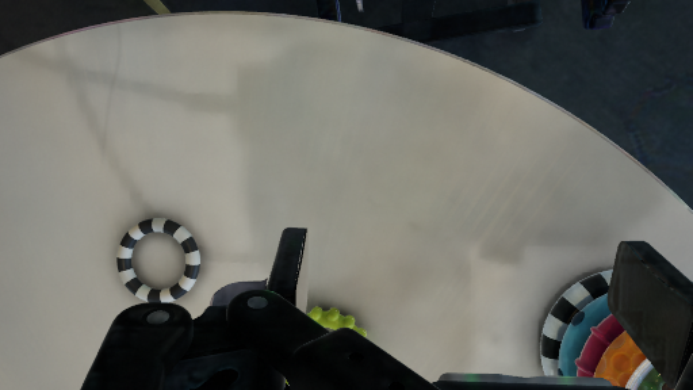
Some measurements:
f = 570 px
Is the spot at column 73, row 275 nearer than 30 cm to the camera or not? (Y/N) N
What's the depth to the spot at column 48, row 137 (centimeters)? 41.8 cm.
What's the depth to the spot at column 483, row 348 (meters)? Close to 0.391 m.
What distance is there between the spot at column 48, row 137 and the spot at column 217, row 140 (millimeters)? The distance is about 128 mm.
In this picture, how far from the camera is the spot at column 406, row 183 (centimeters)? About 39.2 cm from the camera.
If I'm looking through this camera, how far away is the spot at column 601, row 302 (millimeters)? 339 mm.
